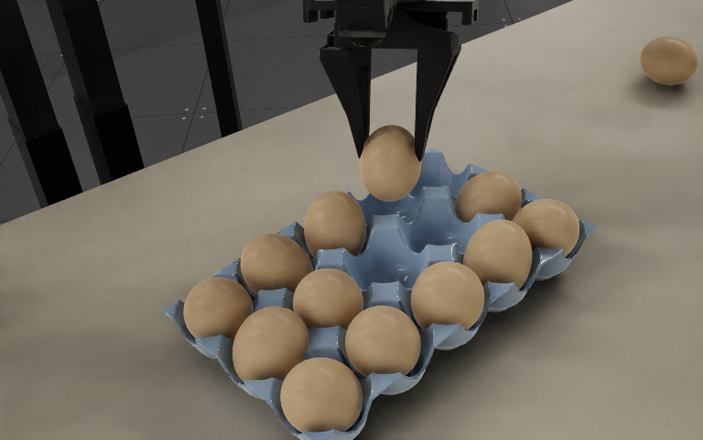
| camera depth of the brown egg at pixel (x=327, y=387) (cm) | 40.4 |
| the surface at (x=352, y=39) camera range (cm) | 43.0 |
| the surface at (x=604, y=206) observed depth (cm) | 58.6 |
| farther one between the surface at (x=62, y=363) and the surface at (x=257, y=109) | surface at (x=257, y=109) |
| the surface at (x=260, y=116) depth (from camera) (cm) | 228.9 |
| viewer distance to the surface at (x=441, y=415) (cm) | 44.7 |
| the surface at (x=62, y=363)–the brown egg at pixel (x=327, y=387) distance (cm) | 19.0 |
